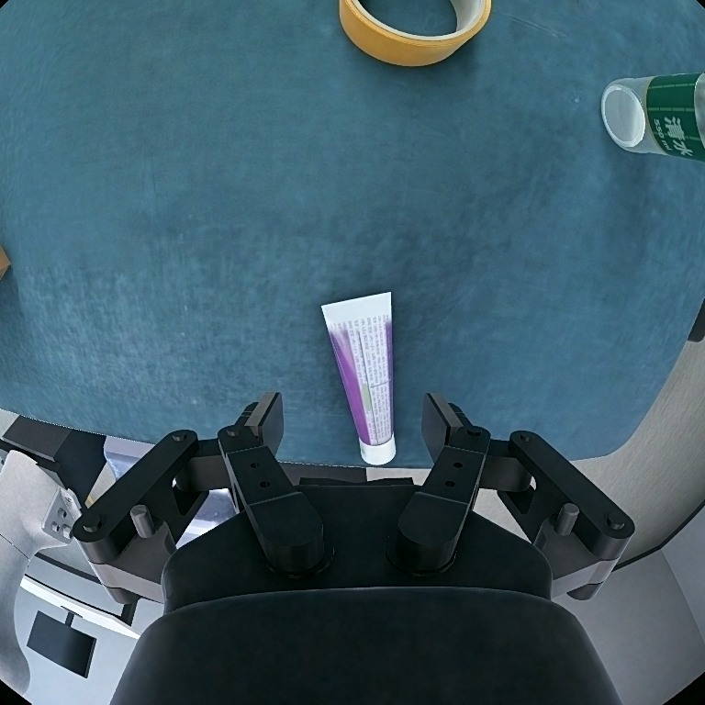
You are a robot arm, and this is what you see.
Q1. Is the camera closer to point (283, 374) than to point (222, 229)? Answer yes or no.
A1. no

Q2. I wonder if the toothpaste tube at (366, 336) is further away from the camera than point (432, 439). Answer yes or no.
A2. yes

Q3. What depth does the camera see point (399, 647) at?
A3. about 20 mm

